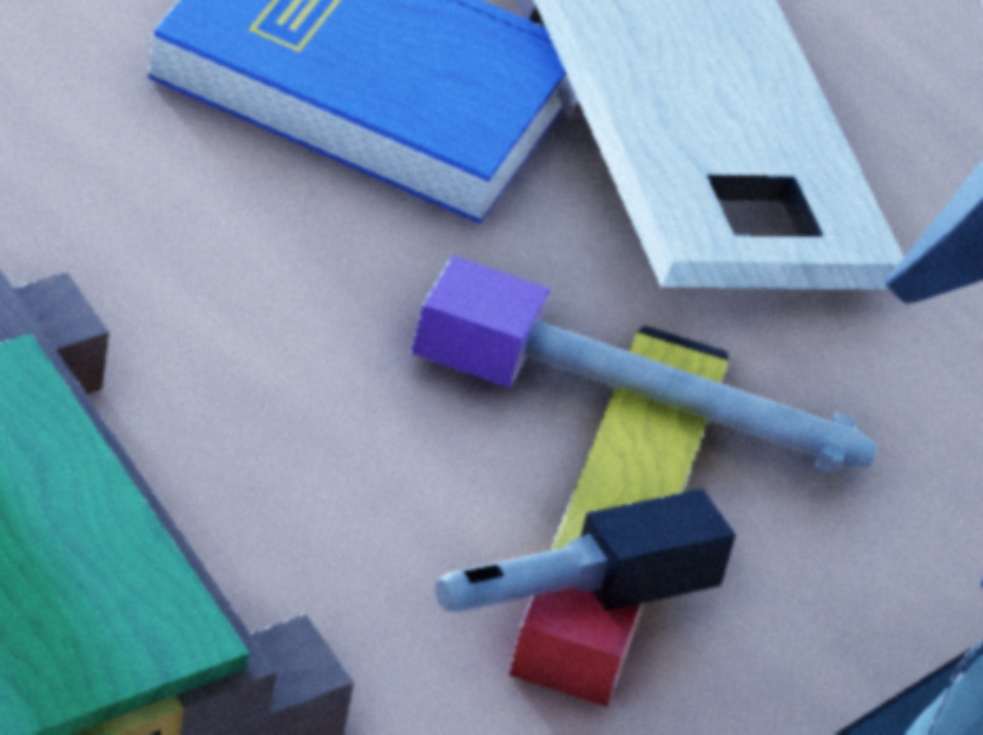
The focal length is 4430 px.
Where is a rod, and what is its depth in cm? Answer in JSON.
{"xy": [499, 322], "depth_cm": 116.1}
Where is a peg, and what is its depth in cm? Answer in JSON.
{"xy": [626, 543], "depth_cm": 109.5}
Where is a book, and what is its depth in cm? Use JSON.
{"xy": [368, 58], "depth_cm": 122.9}
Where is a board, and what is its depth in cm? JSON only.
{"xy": [662, 30], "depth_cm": 124.5}
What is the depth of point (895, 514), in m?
1.163
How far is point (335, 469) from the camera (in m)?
1.145
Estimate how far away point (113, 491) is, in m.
1.064
